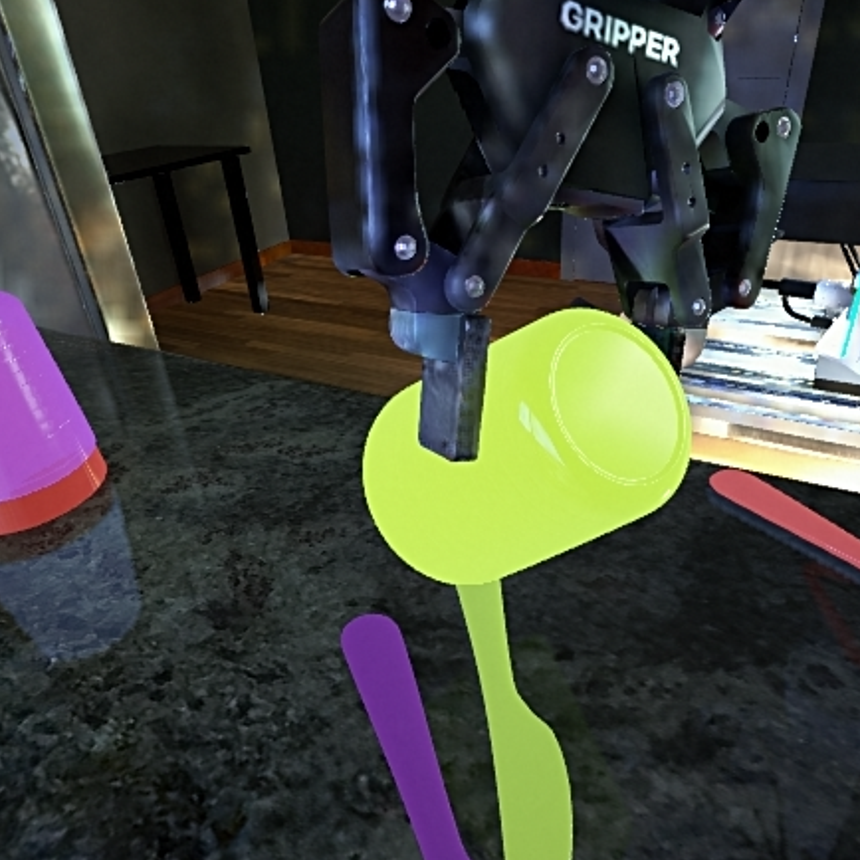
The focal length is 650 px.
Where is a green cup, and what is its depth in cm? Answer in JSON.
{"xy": [549, 456], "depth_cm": 15.1}
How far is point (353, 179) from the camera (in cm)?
14.2
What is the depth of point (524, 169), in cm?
14.7
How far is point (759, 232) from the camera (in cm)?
19.4
